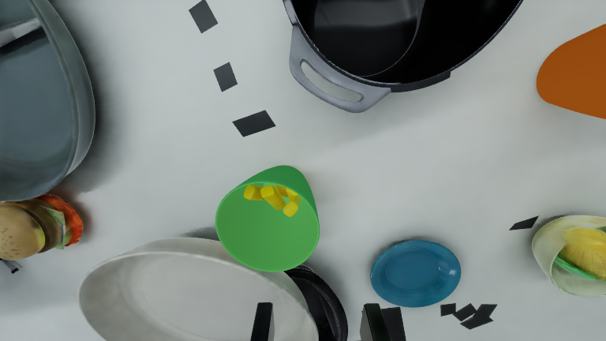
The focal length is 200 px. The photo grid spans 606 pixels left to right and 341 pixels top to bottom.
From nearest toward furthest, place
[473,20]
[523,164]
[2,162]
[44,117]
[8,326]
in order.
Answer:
[473,20], [523,164], [44,117], [2,162], [8,326]

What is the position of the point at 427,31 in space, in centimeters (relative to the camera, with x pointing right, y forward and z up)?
(9.8, 16.1, 10.9)

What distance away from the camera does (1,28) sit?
183 millimetres

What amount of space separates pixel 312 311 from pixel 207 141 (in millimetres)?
259

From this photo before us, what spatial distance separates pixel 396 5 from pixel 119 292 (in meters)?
0.404

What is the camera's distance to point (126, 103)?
0.685 ft

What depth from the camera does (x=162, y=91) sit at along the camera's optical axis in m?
0.201

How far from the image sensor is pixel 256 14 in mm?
173

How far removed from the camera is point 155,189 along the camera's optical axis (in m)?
0.240

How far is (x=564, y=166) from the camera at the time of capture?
0.630ft

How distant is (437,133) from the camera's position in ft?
0.631

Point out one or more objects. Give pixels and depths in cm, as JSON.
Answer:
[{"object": "round blue disc", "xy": [419, 277], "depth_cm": 24.5}]

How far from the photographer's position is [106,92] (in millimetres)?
207

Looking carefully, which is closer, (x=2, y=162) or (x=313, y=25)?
(x=313, y=25)

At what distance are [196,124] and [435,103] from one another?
230mm

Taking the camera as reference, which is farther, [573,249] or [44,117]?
[44,117]

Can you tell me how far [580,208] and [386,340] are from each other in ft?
0.907

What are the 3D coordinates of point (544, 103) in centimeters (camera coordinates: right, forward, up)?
(20.8, 17.6, 5.8)
